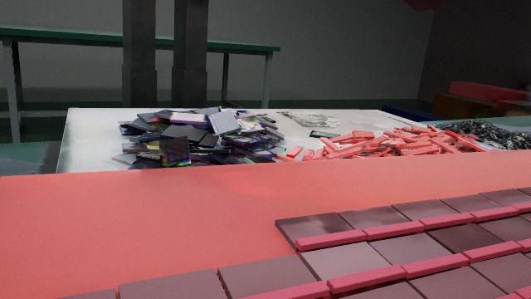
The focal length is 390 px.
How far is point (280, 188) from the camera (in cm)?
19.5
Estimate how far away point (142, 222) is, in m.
0.15
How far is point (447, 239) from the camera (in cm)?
16.3
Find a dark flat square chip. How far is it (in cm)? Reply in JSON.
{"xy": [167, 134], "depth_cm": 28.6}
